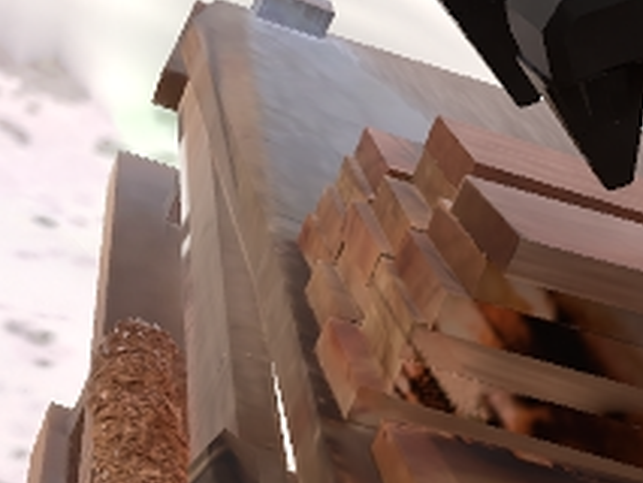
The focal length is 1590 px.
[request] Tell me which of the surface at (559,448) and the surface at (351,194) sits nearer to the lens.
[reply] surface at (559,448)
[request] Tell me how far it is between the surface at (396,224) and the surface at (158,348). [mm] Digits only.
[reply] 464
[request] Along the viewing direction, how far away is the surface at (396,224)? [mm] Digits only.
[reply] 814
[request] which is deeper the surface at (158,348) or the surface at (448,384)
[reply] surface at (158,348)
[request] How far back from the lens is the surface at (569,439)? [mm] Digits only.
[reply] 765
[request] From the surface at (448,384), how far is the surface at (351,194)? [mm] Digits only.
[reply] 192
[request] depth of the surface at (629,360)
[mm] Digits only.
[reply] 752
